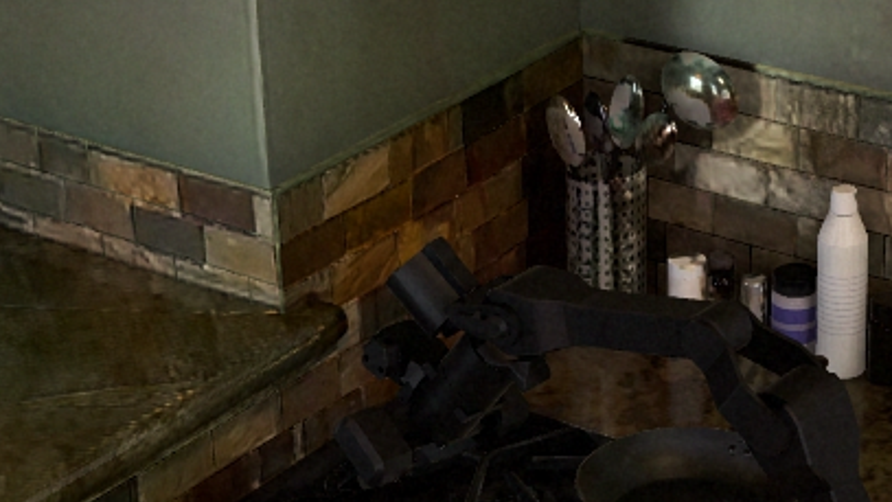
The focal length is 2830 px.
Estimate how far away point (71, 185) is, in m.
2.869
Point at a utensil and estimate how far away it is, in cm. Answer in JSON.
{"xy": [704, 108], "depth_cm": 289.1}
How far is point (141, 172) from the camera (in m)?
2.793
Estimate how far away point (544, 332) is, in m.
2.236
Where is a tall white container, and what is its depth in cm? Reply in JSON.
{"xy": [836, 281], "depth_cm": 284.8}
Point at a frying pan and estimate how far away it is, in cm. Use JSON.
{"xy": [623, 489], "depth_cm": 258.4}
